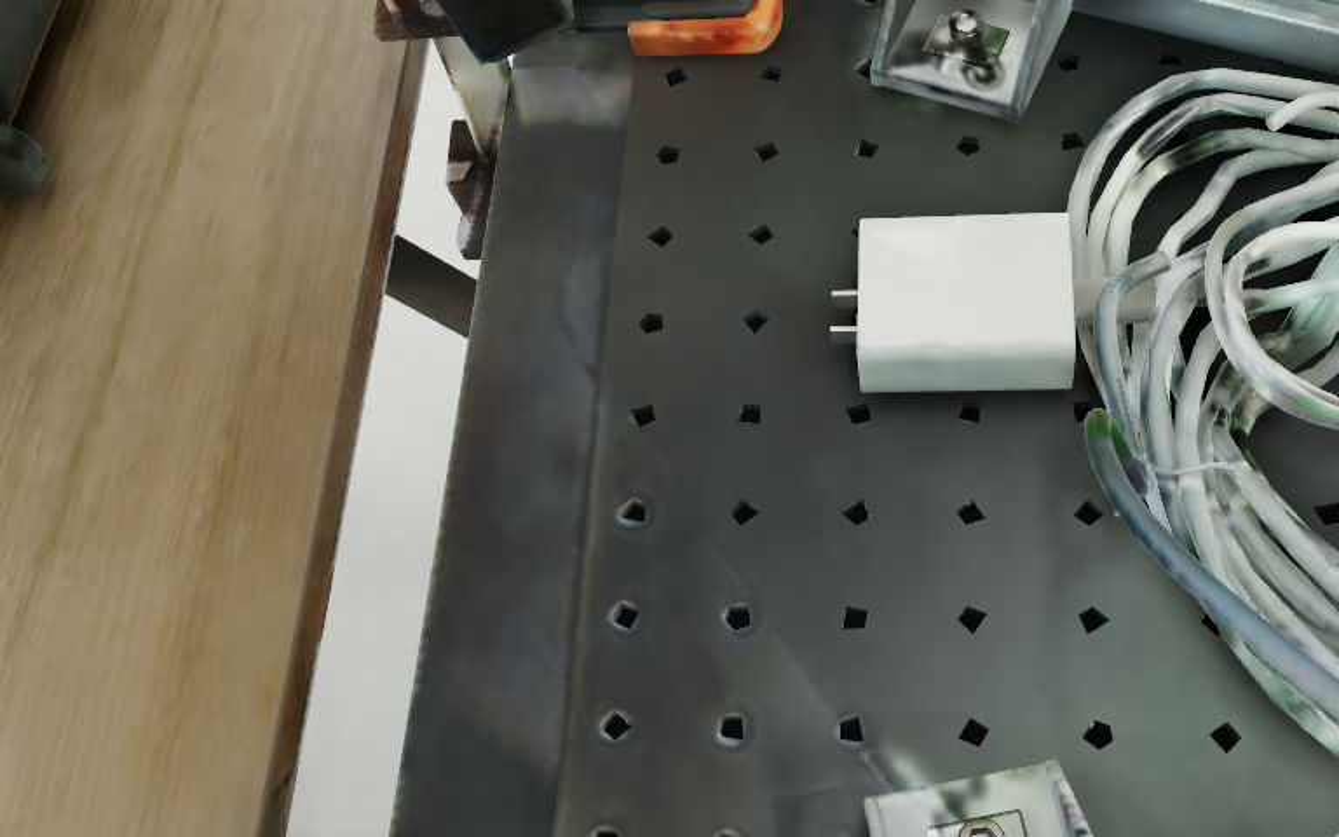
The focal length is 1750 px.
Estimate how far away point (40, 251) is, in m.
0.49
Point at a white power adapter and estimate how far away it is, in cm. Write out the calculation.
Position in the image: (1003, 311)
Edges: (968, 216), (971, 390)
Size in the image = sqrt((971 - 968)**2 + (390 - 216)**2) = 174 px
Physical size ~ 4.0 cm
Distance from the camera = focal length * physical size / size in the image = 1750 * 4.0 / 174 = 40.2 cm
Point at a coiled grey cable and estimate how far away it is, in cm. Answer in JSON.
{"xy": [1270, 630], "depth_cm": 28.0}
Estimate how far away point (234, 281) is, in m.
0.47
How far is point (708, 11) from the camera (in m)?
0.46
